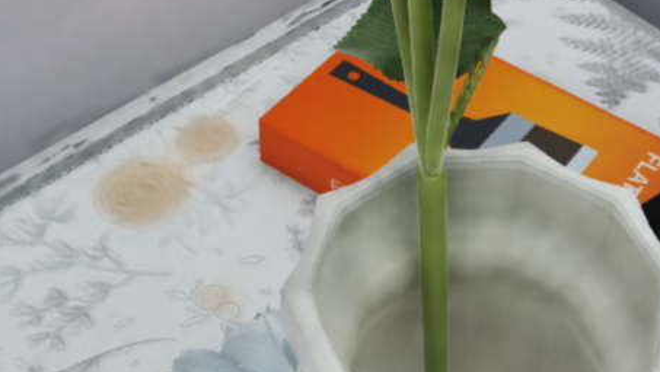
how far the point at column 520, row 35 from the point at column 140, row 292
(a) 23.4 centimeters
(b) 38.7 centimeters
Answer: (a) 23.4 centimeters
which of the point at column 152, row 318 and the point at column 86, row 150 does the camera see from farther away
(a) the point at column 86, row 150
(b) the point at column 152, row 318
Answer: (a) the point at column 86, row 150
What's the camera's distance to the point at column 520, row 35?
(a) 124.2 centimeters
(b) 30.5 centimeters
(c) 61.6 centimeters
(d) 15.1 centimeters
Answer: (c) 61.6 centimeters
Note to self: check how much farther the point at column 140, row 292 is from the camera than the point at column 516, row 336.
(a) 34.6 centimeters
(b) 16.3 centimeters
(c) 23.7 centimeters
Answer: (c) 23.7 centimeters
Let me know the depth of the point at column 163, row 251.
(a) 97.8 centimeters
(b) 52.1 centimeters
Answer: (b) 52.1 centimeters
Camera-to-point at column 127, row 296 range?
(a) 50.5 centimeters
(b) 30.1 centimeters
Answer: (a) 50.5 centimeters
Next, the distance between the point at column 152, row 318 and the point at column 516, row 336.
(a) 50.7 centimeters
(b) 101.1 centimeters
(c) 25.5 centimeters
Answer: (c) 25.5 centimeters
